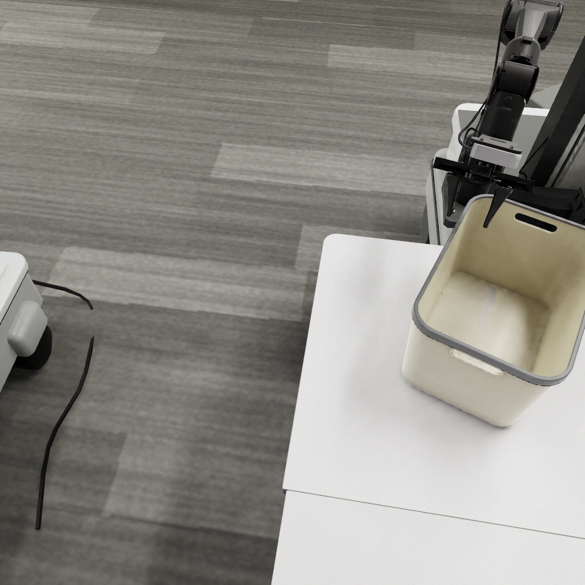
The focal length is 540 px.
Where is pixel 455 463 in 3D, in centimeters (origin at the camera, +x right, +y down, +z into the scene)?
(27.9, 29.2, 92.4)

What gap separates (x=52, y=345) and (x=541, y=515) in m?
1.65

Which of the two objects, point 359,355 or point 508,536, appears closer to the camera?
point 508,536

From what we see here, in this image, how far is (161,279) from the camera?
2.11 m

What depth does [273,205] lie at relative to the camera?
2.37m

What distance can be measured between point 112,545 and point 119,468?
21.9cm

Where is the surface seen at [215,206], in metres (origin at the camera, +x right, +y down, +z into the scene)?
(-0.339, -0.377, 2.362)

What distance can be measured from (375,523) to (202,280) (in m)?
1.40

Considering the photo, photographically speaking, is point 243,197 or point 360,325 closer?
point 360,325

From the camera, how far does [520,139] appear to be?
1.69 m

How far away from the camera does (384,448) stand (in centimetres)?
93.8

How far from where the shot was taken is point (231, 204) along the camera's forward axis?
7.774 feet

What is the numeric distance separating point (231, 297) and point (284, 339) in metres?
0.28

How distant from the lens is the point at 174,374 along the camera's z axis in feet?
6.10

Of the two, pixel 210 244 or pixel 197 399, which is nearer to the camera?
pixel 197 399

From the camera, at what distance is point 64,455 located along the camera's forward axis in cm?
168.4

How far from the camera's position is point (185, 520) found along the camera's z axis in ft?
5.15

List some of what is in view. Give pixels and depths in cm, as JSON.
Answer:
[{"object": "beige bin", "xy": [489, 285], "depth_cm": 115.4}]
